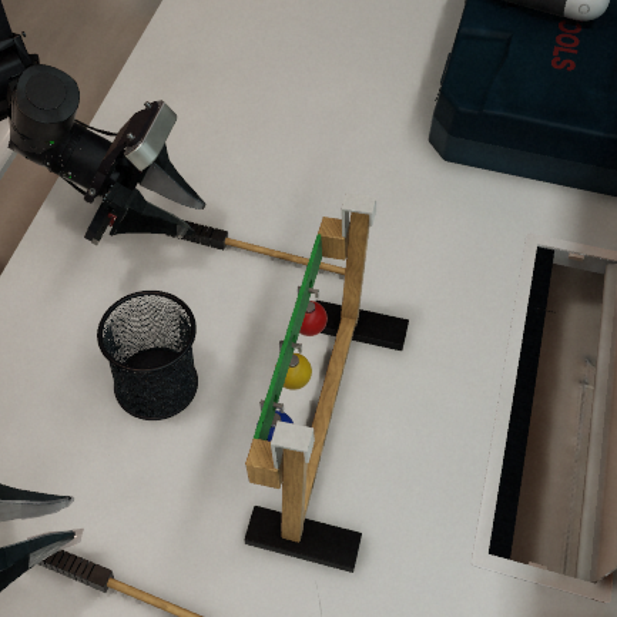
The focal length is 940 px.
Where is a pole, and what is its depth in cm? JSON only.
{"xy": [218, 237], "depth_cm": 104.7}
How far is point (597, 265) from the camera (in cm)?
105.2
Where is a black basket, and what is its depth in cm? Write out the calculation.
Pixel: (154, 403)
Endpoints: (145, 290), (149, 420)
Size in pixels = √((149 - 145)² + (420 - 290)²) = 130 px
Real size ≈ 12.9 cm
Depth = focal length · real size / size in pixels = 940 · 12.9 / 130 = 93.3 cm
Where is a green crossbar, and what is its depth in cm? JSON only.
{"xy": [329, 230], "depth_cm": 87.1}
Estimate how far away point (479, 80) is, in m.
1.094
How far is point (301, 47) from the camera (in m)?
1.271
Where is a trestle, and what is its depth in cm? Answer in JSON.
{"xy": [297, 529], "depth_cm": 81.3}
